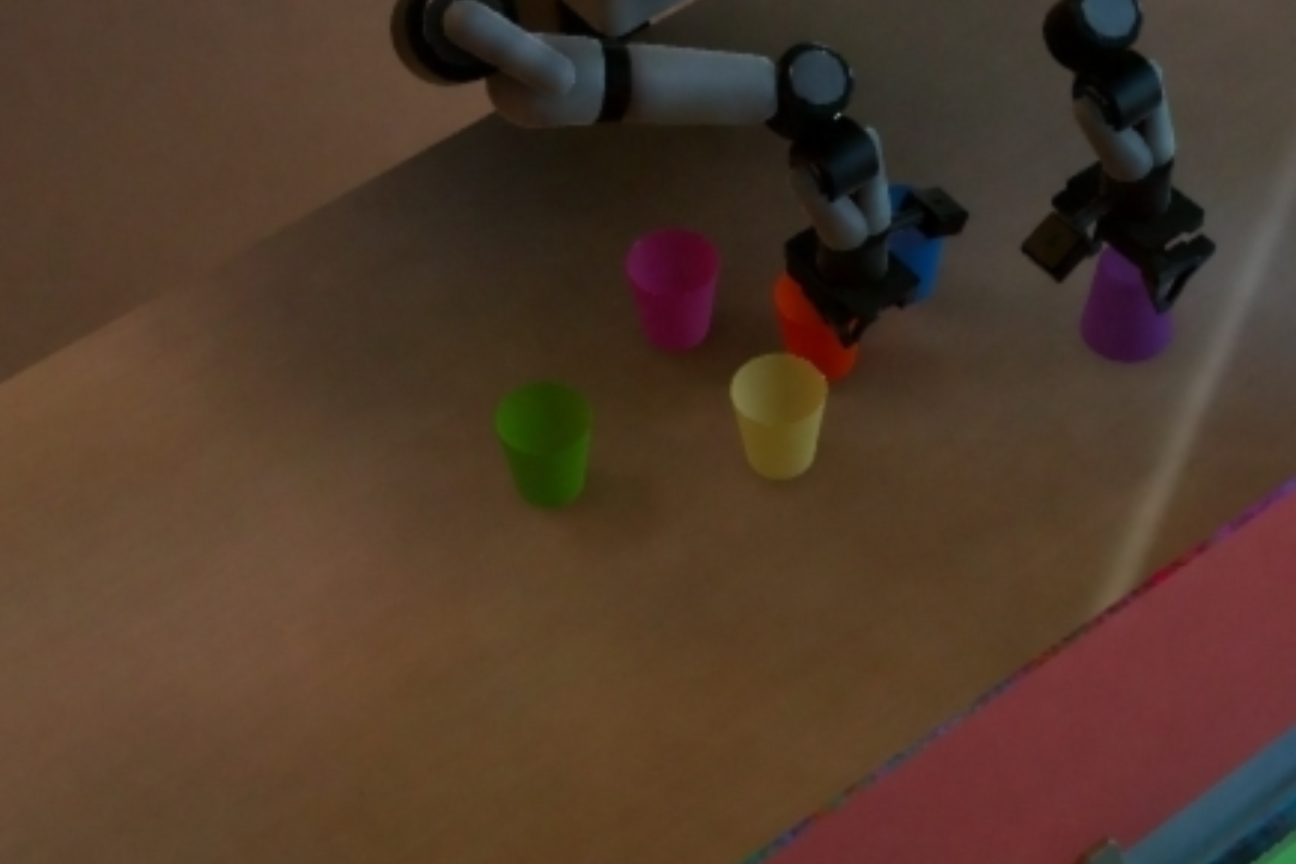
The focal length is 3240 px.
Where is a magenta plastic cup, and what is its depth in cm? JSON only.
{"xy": [674, 275], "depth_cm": 278.4}
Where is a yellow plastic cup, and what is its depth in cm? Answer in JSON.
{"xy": [764, 394], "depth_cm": 267.9}
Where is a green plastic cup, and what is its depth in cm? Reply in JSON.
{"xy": [561, 415], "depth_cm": 266.1}
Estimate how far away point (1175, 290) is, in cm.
268.4
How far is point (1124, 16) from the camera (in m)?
2.55
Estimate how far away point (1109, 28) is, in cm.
254.2
